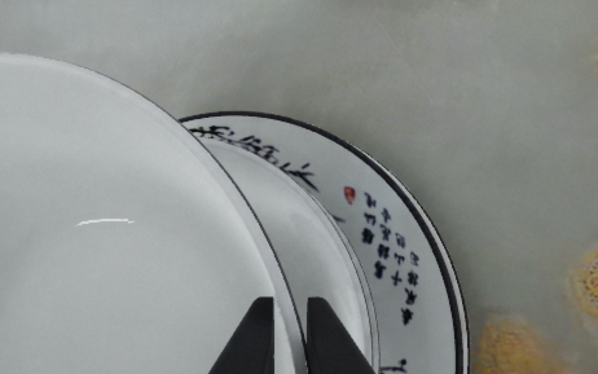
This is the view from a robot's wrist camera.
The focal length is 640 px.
Query: which one is more distant point (x=526, y=157) or point (x=48, y=17)
Options: point (x=526, y=157) | point (x=48, y=17)
Result: point (x=48, y=17)
Query: Find the distance between point (x=339, y=80) and the camera.
Options: 6.1 inches | 11.9 inches
Result: 11.9 inches
Query: nearer the camera? point (x=583, y=189) or point (x=176, y=242)
Options: point (x=583, y=189) | point (x=176, y=242)
Result: point (x=176, y=242)
Query: How far away from the viewer does point (x=39, y=87) sit?
Options: 10.2 inches | 4.8 inches | 2.3 inches | 1.1 inches
Result: 4.8 inches
Query: Please determine how far apart point (x=583, y=189) and point (x=39, y=87) are.
Options: 15.0 inches | 26.0 inches | 8.6 inches
Result: 8.6 inches
